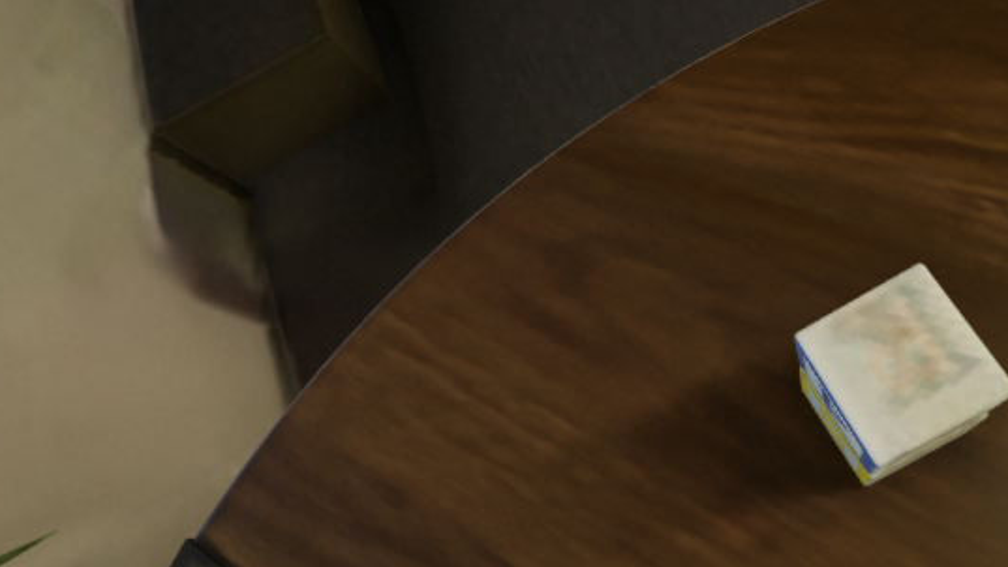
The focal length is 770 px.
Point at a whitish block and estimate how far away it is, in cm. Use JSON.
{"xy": [871, 365], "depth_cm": 15.0}
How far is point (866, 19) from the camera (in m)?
0.242
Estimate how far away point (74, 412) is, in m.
0.747
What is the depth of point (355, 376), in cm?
25.3
